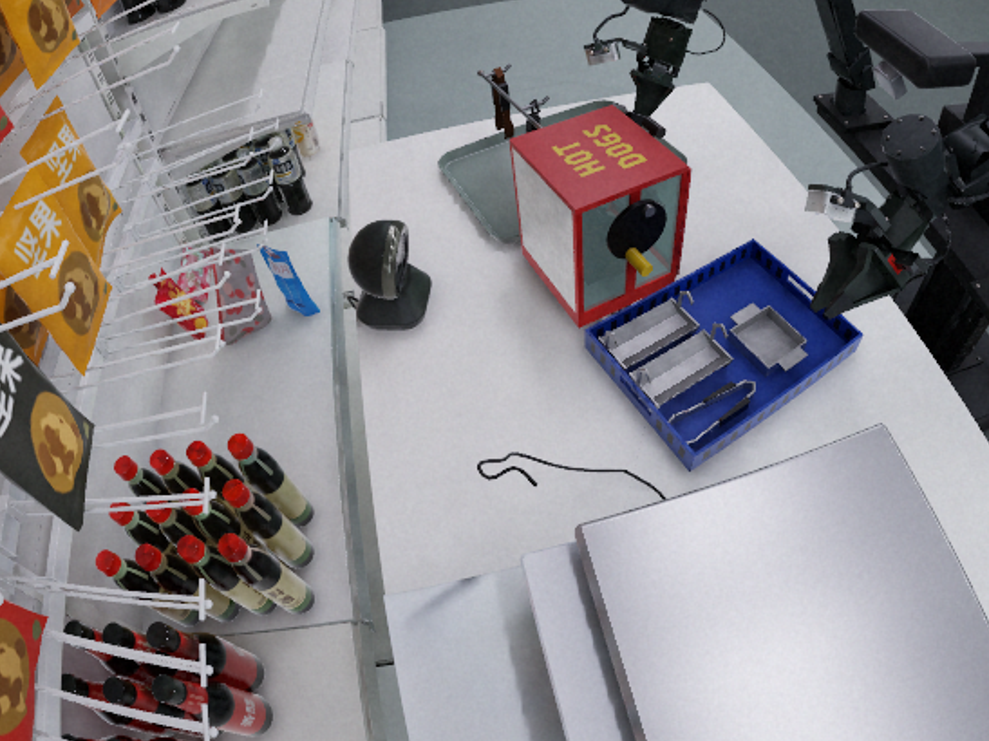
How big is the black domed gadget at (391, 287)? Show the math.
True span ≈ 14.4 cm
Edges: (380, 220), (399, 330)
Span in pixels = √((399 − 380)² + (330 − 220)²) = 112 px
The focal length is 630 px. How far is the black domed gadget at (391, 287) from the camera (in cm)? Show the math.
Distance = focal length × true span ÷ span in pixels = 630 × 14.4 ÷ 112 = 81.0 cm
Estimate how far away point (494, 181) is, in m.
1.002
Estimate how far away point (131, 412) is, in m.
0.958
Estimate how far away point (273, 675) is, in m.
0.738
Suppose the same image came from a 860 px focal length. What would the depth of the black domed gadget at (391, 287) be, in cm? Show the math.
Distance = focal length × true span ÷ span in pixels = 860 × 14.4 ÷ 112 = 110.6 cm
